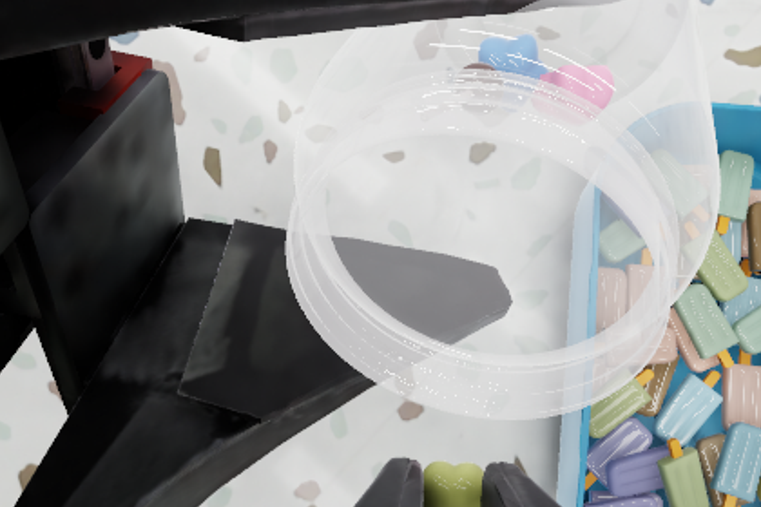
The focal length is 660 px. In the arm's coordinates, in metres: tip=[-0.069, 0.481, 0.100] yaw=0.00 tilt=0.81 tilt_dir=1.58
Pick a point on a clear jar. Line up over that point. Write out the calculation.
Clear jar: at (566, 118)
Going straight down, the gripper lands at: (440, 391)
Error right in the picture ≈ 0.014 m
Error up in the picture ≈ 0.043 m
Picture right, in the arm's axes = (cos(yaw), sin(yaw)) = (cos(0.00), sin(0.00)) = (1.000, 0.000)
Picture up, in the arm's axes = (-sin(yaw), cos(yaw)) = (0.000, 1.000)
Move = error right · picture right + error up · picture up = 0.014 · (1.000, 0.000) + 0.043 · (0.000, 1.000) = (0.014, 0.043) m
New position = tip + move = (-0.069, 0.481) + (0.014, 0.043) = (-0.055, 0.524) m
Length of the move = √(0.014² + 0.043²) = 0.045 m
Lined up already (within 0.02 m)? 0.045 ≥ 0.02, so no
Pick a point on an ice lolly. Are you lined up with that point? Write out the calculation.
Ice lolly: at (740, 469)
Going straight down, the gripper lands at: (440, 391)
Error right in the picture ≈ 0.113 m
Error up in the picture ≈ -0.028 m
Picture right, in the arm's axes = (cos(yaw), sin(yaw)) = (cos(0.00), sin(0.00)) = (1.000, 0.000)
Picture up, in the arm's axes = (-sin(yaw), cos(yaw)) = (0.000, 1.000)
Move = error right · picture right + error up · picture up = 0.113 · (1.000, 0.000) + (-0.028) · (0.000, 1.000) = (0.113, -0.028) m
New position = tip + move = (-0.069, 0.481) + (0.113, -0.028) = (0.044, 0.453) m
Length of the move = √(0.113² + (-0.028)²) = 0.116 m
Lined up (within 0.02 m)? 0.116 ≥ 0.02, so no
